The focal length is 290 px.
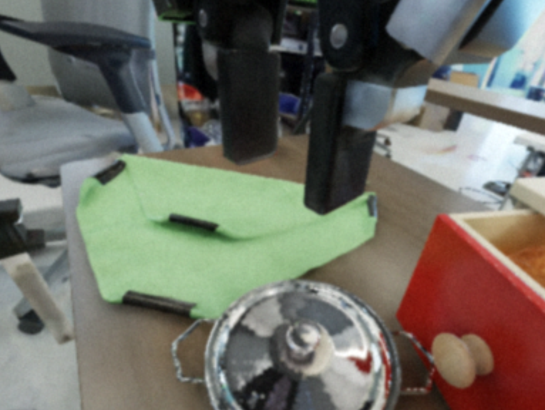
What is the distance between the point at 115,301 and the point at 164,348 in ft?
0.17

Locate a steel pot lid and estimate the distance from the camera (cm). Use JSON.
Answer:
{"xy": [286, 358], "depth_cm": 14.5}

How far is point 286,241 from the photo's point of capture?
0.28m

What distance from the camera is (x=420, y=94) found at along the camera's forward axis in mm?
63

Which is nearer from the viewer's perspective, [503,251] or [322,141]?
[322,141]

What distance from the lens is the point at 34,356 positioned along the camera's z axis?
3.060ft

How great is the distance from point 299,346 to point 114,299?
0.14 meters

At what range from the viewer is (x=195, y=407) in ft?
0.52

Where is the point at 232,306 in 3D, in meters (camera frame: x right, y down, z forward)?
(-0.020, 0.061, 0.172)

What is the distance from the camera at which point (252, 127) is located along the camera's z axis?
0.11 meters

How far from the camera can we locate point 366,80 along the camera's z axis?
0.196ft

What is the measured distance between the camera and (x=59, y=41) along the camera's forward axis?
0.66 metres

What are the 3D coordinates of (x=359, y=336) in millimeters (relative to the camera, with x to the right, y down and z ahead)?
(53, 78, 158)

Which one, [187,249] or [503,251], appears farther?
[187,249]

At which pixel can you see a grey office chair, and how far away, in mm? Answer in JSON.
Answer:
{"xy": [104, 23], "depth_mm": 1015}

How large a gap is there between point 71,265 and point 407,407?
0.26 metres

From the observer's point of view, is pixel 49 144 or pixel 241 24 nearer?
pixel 241 24

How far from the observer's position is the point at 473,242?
125 mm

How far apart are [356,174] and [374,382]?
11.6 cm
